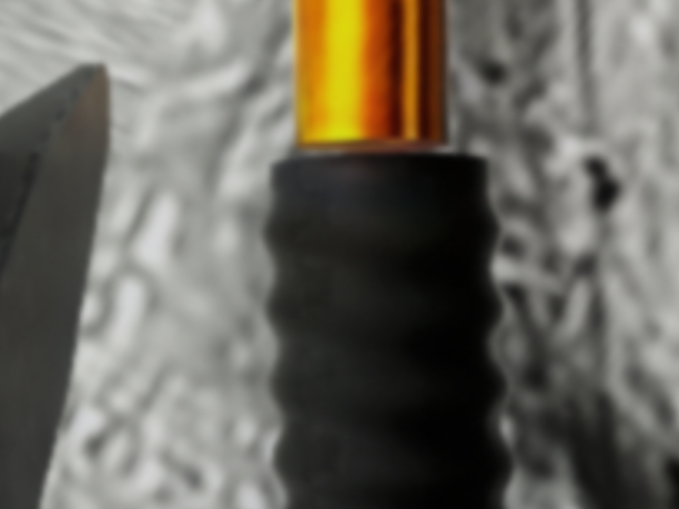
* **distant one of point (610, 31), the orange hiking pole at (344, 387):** point (610, 31)
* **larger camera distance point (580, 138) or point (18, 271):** point (580, 138)
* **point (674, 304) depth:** 7.3 inches
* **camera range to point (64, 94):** 4.5 inches
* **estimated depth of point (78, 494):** 7.2 inches
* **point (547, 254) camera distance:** 7.3 inches
